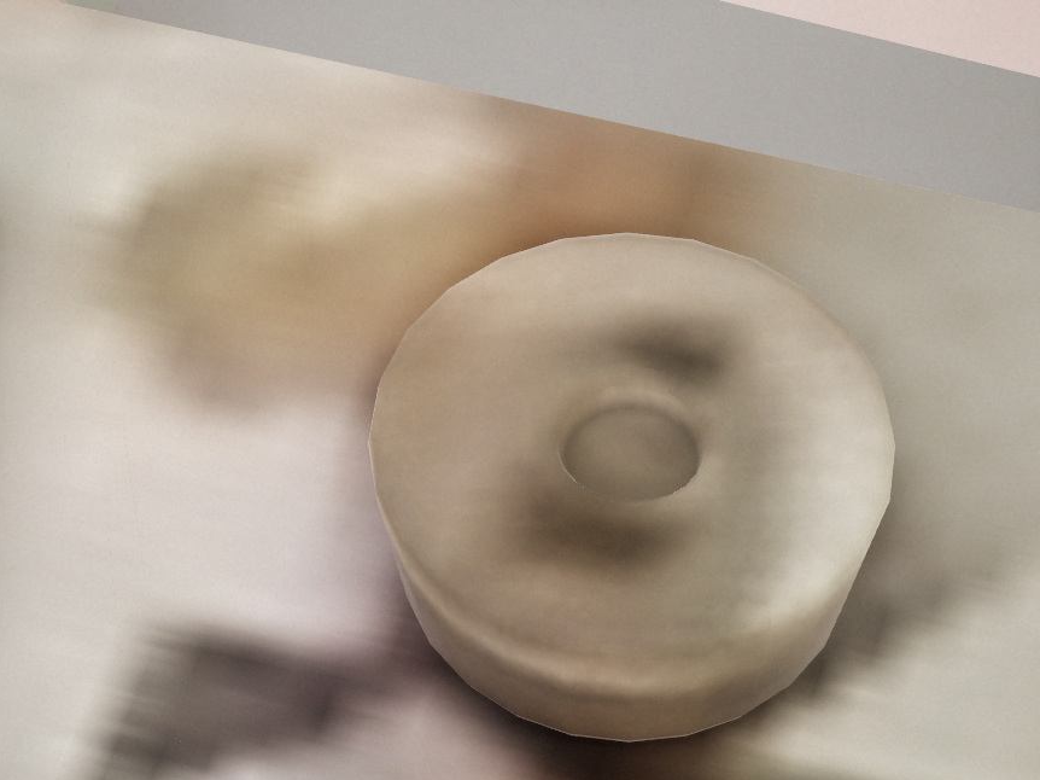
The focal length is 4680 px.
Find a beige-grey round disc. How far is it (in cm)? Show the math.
Location: (716, 513)
Opposite edges: (394, 558), (886, 405)
Apparent span = √((886 − 394)² + (558 − 405)²) = 515 px
Actual span ≈ 6.3 cm
Distance from the camera = focal length × actual span ÷ apparent span = 4680 × 6.3 ÷ 515 = 57.3 cm
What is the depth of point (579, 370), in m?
0.566
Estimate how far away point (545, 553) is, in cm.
54.9
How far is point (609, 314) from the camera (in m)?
0.570
